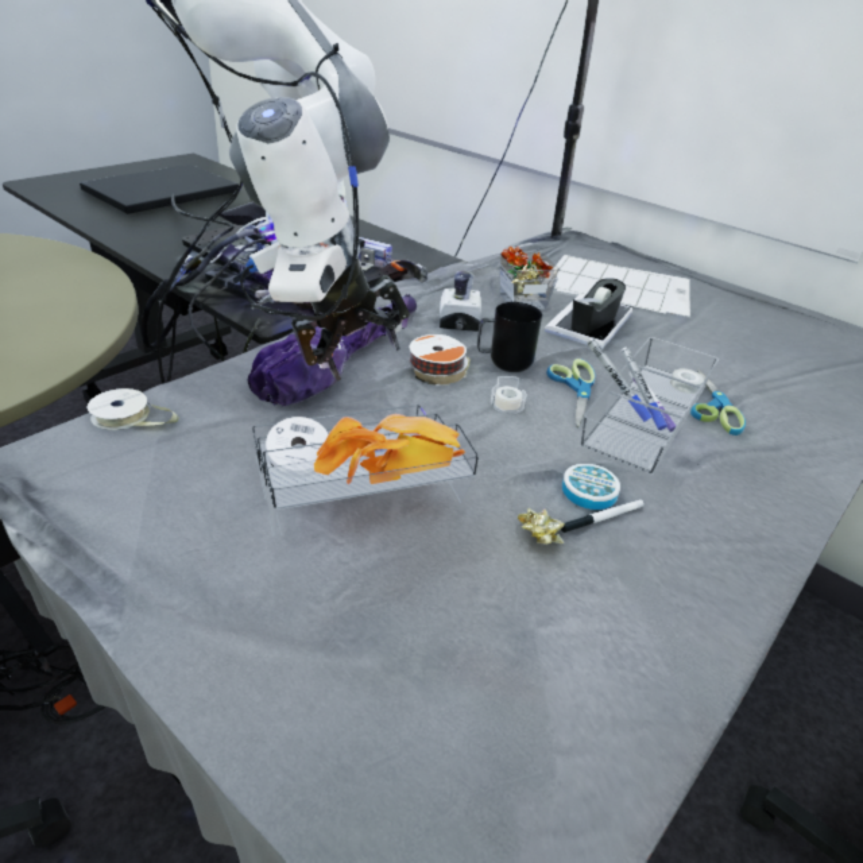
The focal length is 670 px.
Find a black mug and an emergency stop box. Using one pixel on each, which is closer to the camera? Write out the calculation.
Black mug: at (507, 322), depth ≈ 113.7 cm
Emergency stop box: at (463, 301), depth ≈ 130.0 cm
Comparison: 113.7 < 130.0
Closer to the camera: black mug
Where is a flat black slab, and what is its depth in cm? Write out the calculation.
Location: (177, 181)
Opposite edges: (98, 198), (224, 178)
Apparent size = sqrt((224 - 98)^2 + (198 - 178)^2) = 128 px
Real size ≈ 34.8 cm
Depth = focal length * real size / apparent size = 670 * 34.8 / 128 = 182.2 cm
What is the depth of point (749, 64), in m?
1.419
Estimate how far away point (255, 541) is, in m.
0.825
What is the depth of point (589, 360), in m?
1.262
